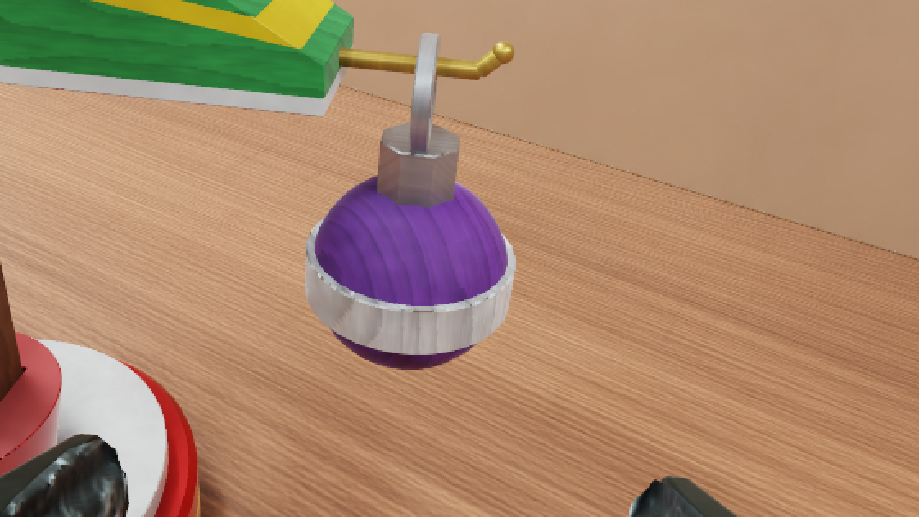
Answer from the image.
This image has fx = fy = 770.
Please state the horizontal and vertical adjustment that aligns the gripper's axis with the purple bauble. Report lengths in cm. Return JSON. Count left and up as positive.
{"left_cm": -0.6, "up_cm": 0.9}

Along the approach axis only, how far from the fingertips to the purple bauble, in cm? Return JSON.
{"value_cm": 3.5}

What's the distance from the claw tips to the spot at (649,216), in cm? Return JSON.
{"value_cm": 31.1}

